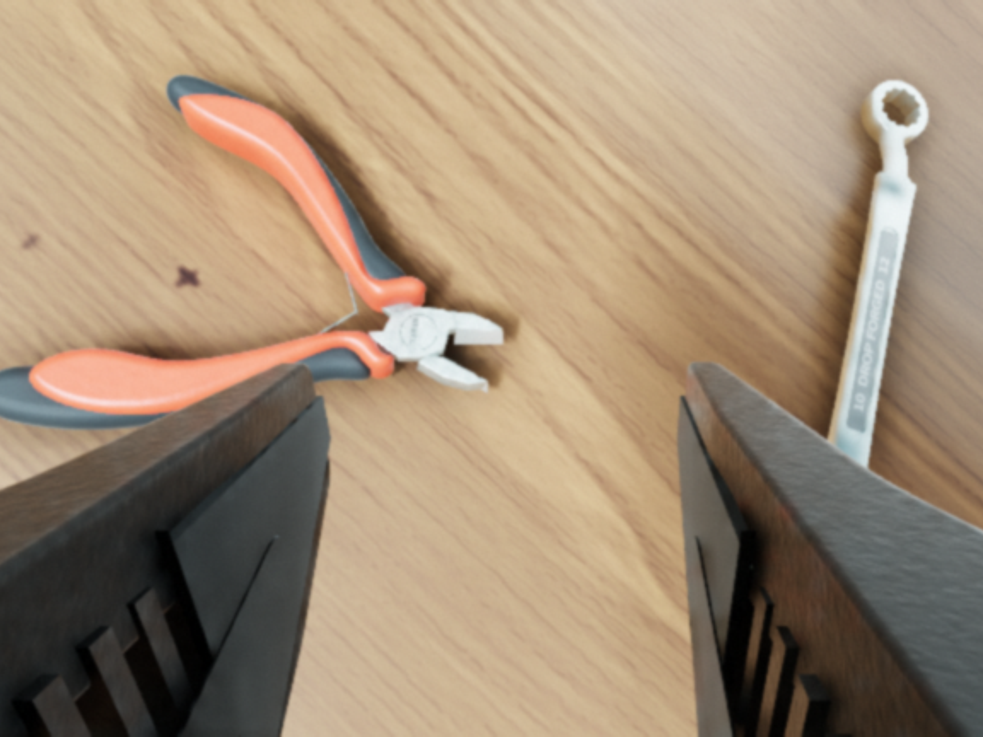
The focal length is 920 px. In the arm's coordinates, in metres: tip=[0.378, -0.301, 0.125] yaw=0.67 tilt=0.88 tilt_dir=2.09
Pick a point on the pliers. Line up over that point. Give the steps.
Pliers: pixel (94, 376)
Where the gripper would land: (441, 536)
Error right in the picture ≈ -0.080 m
Error up in the picture ≈ 0.033 m
Picture right, in the arm's axes = (cos(yaw), sin(yaw)) = (cos(0.67), sin(0.67)) = (0.784, 0.621)
Picture up, in the arm's axes = (-sin(yaw), cos(yaw)) = (-0.621, 0.784)
Move = error right × picture right + error up × picture up = -0.080 × (0.784, 0.621) + 0.033 × (-0.621, 0.784) = (-0.083, -0.024) m
Target = tip + move = (0.378, -0.301) + (-0.083, -0.024) = (0.295, -0.325) m
Distance to move = √((-0.083)² + (-0.024)²) = 0.086 m
Lined up before moving (within 0.02 m)? 0.086 ≥ 0.02, so no
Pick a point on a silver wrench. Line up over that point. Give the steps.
Silver wrench: pixel (891, 183)
Where the gripper would land: (441, 536)
Error right in the picture ≈ 0.121 m
Error up in the picture ≈ 0.099 m
Picture right, in the arm's axes = (cos(yaw), sin(yaw)) = (cos(0.67), sin(0.67)) = (0.784, 0.621)
Picture up, in the arm's axes = (-sin(yaw), cos(yaw)) = (-0.621, 0.784)
Move = error right × picture right + error up × picture up = 0.121 × (0.784, 0.621) + 0.099 × (-0.621, 0.784) = (0.033, 0.153) m
Target = tip + move = (0.378, -0.301) + (0.033, 0.153) = (0.411, -0.148) m
Distance to move = √(0.033² + 0.153²) = 0.157 m
Lined up before moving (within 0.02 m)? 0.157 ≥ 0.02, so no
